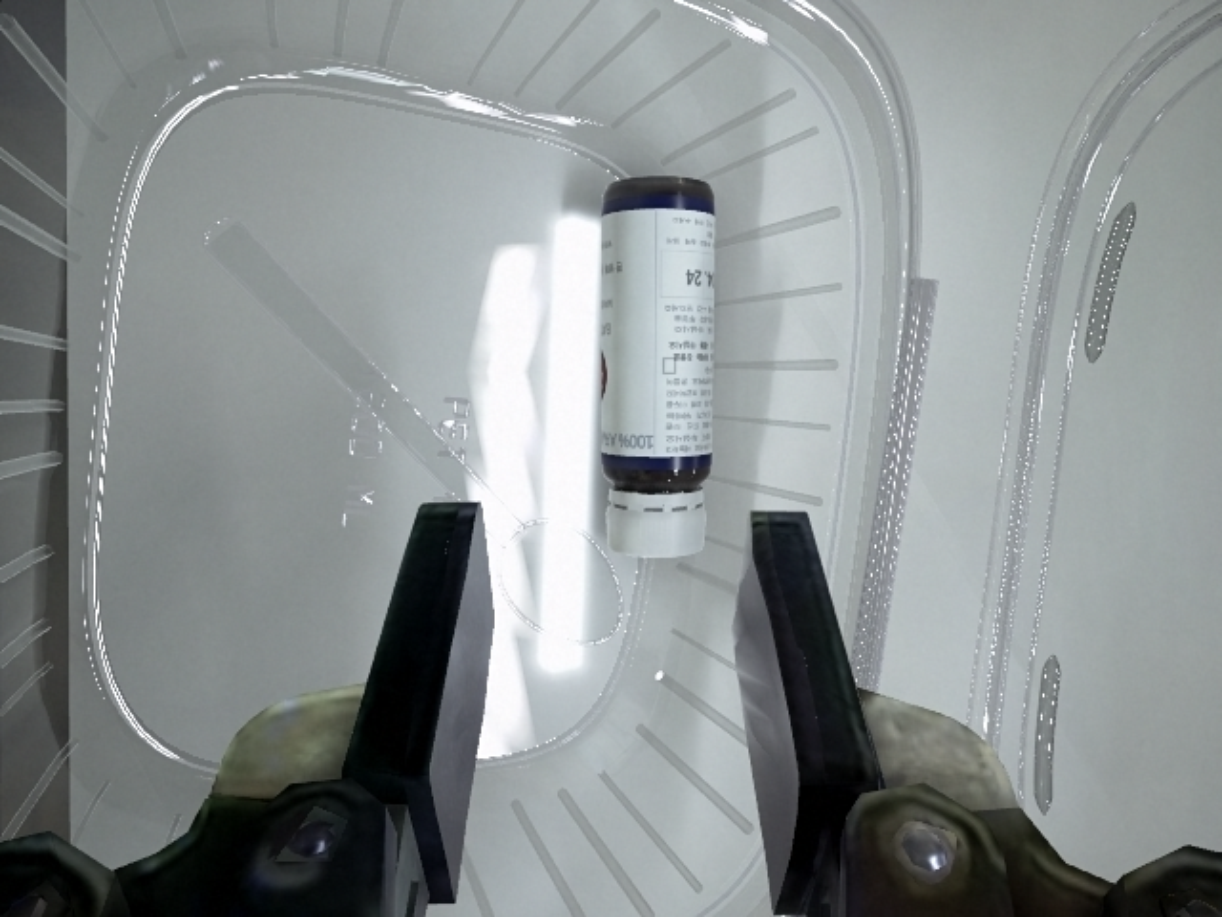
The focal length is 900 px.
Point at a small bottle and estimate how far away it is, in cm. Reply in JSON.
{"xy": [676, 293], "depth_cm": 18.2}
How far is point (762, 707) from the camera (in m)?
0.089
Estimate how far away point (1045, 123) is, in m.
0.245
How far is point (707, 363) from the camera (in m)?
0.188
